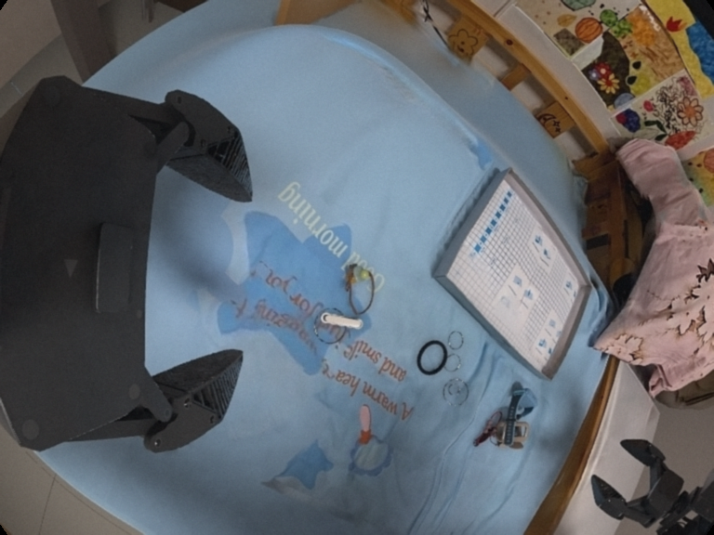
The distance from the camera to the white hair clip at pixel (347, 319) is 379 mm.
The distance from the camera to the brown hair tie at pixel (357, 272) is 374 mm.
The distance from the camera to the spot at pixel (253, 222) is 322 mm.
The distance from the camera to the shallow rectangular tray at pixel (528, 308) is 510 mm.
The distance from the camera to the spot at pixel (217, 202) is 307 mm.
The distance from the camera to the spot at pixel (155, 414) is 86 mm.
